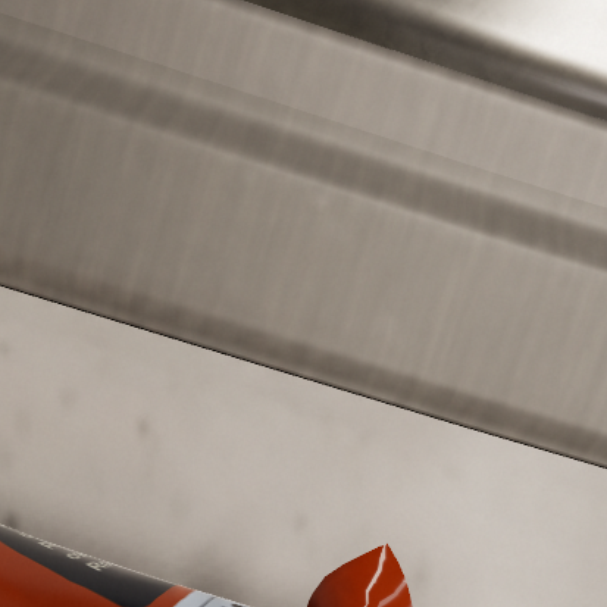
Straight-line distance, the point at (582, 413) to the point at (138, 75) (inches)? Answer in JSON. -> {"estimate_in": 3.5}
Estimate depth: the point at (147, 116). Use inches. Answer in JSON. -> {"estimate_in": 5.7}
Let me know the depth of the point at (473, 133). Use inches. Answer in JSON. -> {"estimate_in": 6.0}
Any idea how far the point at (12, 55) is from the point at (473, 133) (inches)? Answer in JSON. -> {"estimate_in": 2.9}
